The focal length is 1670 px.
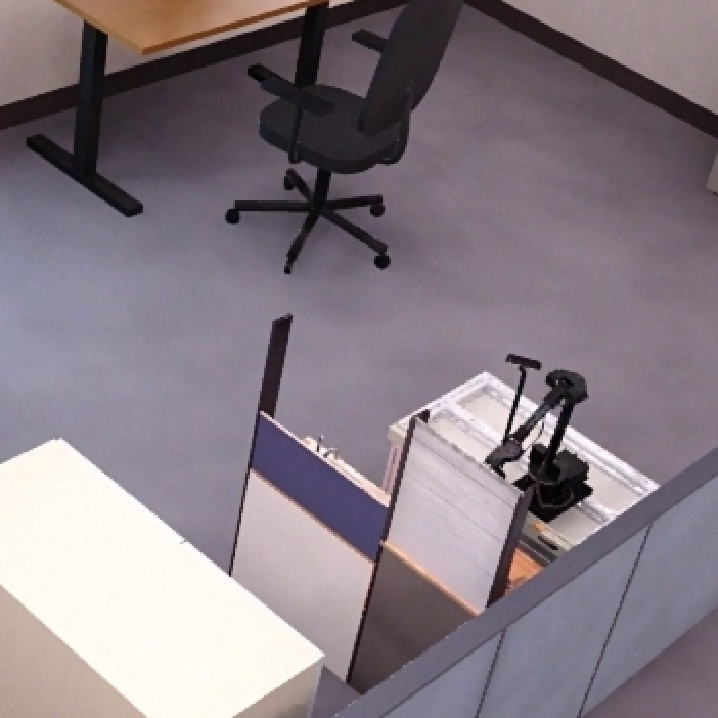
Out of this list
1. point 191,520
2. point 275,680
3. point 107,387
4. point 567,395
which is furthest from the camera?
point 107,387

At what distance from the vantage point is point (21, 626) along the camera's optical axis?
11.670 ft

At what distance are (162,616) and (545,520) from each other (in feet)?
3.911

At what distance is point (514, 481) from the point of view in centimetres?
441.5

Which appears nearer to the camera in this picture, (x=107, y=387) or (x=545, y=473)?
(x=545, y=473)

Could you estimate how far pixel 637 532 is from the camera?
401.0 cm

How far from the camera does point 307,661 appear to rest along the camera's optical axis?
138.86 inches

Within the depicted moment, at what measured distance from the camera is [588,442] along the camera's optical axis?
15.223 feet

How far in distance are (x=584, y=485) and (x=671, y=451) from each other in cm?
117.4

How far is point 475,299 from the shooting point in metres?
6.066

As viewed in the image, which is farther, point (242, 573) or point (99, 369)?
point (99, 369)

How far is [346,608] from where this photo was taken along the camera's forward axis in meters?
4.341

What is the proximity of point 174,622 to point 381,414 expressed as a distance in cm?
196.9

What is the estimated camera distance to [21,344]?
17.683ft

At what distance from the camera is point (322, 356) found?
5621mm

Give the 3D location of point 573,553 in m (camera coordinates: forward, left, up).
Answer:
(3.896, -0.502, -0.454)

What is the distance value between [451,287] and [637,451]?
3.303ft

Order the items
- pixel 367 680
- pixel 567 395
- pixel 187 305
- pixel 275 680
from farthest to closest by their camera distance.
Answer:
pixel 187 305
pixel 367 680
pixel 567 395
pixel 275 680

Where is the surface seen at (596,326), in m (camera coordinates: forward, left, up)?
(6.063, -0.861, 0.119)

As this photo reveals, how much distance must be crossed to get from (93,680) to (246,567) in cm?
118.2

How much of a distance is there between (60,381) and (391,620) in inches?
62.09

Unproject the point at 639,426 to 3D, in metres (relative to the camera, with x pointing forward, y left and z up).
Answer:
(5.617, -0.943, -0.227)

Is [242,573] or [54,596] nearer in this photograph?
[54,596]
